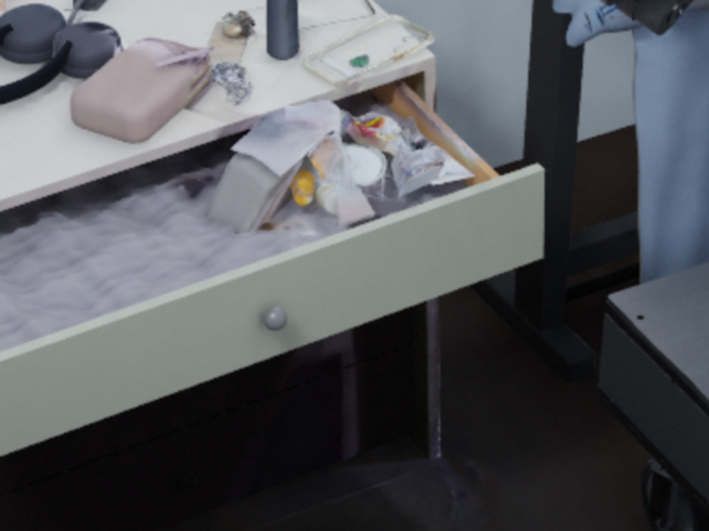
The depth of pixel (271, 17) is 12ft.
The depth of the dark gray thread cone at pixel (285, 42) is 12ft.
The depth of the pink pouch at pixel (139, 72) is 12ft.
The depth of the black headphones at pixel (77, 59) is 12ft.
